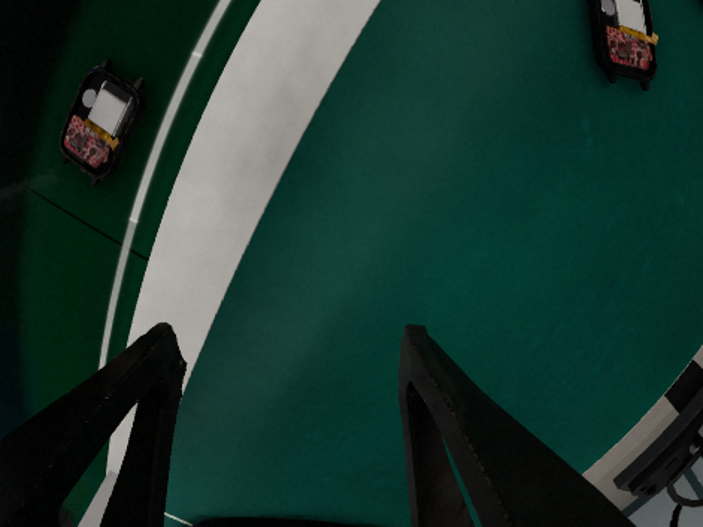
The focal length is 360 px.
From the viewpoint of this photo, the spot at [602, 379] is 18.1 cm away.
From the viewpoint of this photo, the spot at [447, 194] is 14.2 cm away.
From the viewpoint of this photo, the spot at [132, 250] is 15.4 cm away.
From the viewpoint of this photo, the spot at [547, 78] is 12.2 cm away.
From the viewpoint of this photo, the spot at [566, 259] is 15.2 cm away.
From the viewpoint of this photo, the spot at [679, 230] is 14.5 cm away.
